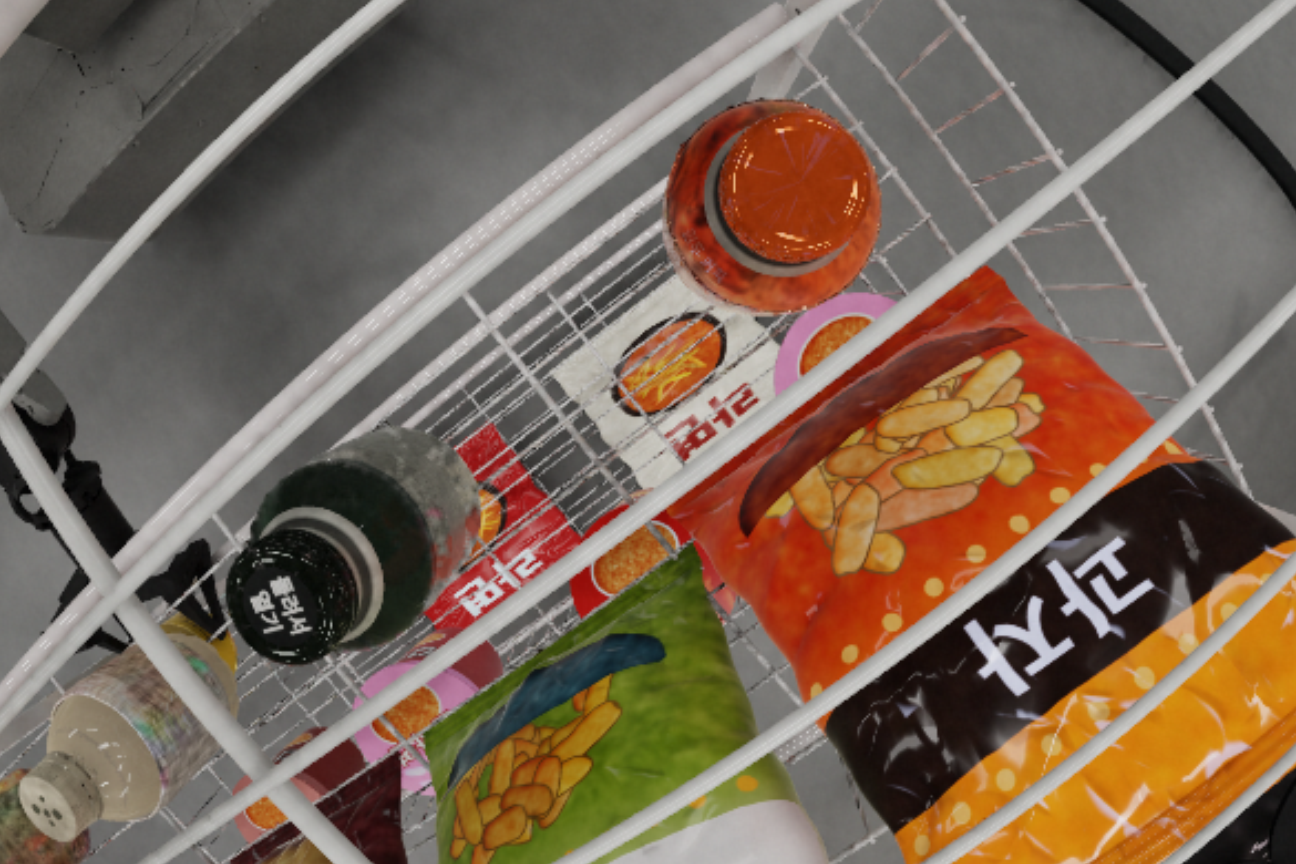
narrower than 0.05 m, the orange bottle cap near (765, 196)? Yes
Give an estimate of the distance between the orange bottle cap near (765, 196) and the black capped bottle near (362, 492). 0.148 m
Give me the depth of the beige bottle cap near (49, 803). 0.215 m
